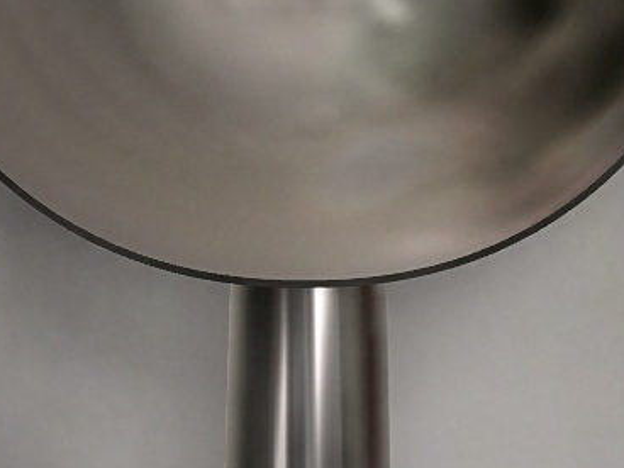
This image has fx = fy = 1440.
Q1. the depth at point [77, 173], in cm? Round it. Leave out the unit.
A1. 17

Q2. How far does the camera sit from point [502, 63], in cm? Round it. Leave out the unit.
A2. 19

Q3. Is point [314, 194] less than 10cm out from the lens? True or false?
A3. false

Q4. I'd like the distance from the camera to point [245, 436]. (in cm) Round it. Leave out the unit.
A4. 15

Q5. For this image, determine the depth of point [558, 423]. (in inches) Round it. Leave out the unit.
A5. 8

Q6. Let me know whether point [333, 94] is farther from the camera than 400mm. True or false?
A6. false

